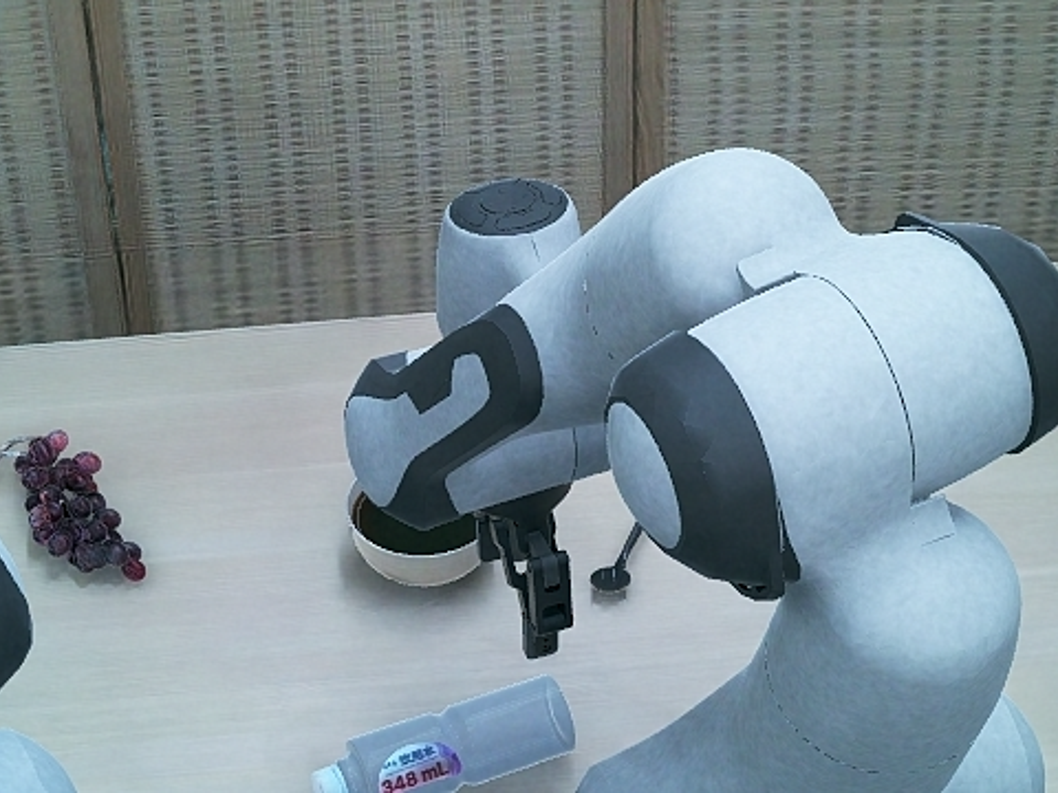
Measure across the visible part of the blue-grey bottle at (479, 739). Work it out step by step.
Actual size ≈ 16.2 cm
Endpoints: (346, 783), (570, 710)
Size in the image = √((570 - 346)² + (783 - 710)²) = 236 px
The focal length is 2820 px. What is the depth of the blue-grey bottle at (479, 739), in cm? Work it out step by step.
Distance from the camera = focal length × actual size / size in the image = 2820 × 16.2 / 236 = 193.6 cm
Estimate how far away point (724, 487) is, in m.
1.166
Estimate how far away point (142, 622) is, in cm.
206.7
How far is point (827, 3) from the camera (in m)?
2.561
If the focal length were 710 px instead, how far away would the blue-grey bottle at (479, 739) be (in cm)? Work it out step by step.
Distance from the camera = focal length × actual size / size in the image = 710 × 16.2 / 236 = 48.7 cm
